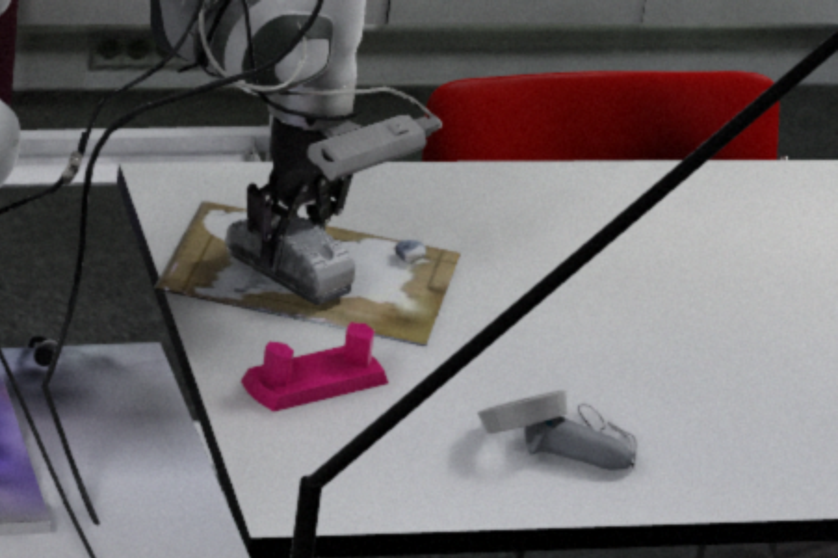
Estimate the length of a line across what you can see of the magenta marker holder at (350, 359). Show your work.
Actual span ≈ 13.5 cm
Opposite edges: (241, 384), (371, 352)
Apparent span = √((371 − 241)² + (384 − 352)²) = 134 px
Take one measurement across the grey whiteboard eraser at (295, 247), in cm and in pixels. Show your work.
Actual span ≈ 7.5 cm
Opposite edges: (275, 282), (311, 221)
Apparent span = √((311 − 275)² + (282 − 221)²) = 71 px
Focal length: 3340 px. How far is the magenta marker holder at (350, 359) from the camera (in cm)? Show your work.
Depth = focal length × actual span / apparent span = 3340 × 13.5 / 134 = 336.5 cm
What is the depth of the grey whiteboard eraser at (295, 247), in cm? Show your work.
Depth = focal length × actual span / apparent span = 3340 × 7.5 / 71 = 352.8 cm
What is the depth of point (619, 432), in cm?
334.2
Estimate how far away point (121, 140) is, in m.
3.887
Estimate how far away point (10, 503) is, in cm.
306.0
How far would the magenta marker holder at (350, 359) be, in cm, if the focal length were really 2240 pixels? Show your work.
Depth = focal length × actual span / apparent span = 2240 × 13.5 / 134 = 225.7 cm
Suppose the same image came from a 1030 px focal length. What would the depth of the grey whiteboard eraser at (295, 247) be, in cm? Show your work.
Depth = focal length × actual span / apparent span = 1030 × 7.5 / 71 = 108.8 cm
